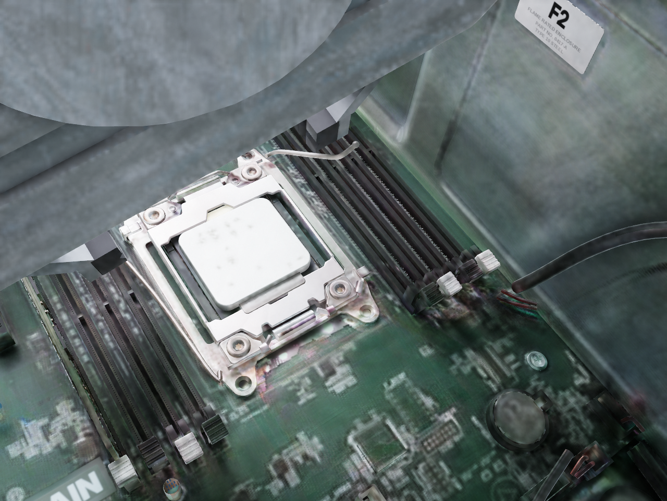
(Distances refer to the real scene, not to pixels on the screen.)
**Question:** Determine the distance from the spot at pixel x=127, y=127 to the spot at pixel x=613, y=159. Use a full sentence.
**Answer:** Taking depth into account, the spot at pixel x=127, y=127 and the spot at pixel x=613, y=159 are 14.9cm apart.

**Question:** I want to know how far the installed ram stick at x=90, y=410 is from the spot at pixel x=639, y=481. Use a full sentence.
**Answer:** The distance separating the installed ram stick at x=90, y=410 and the spot at pixel x=639, y=481 is roughly 20.0cm.

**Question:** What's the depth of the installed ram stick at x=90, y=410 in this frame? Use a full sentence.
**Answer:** The installed ram stick at x=90, y=410 appears at a camera distance of 20.0cm.

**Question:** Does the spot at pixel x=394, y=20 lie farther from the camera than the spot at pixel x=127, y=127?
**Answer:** yes

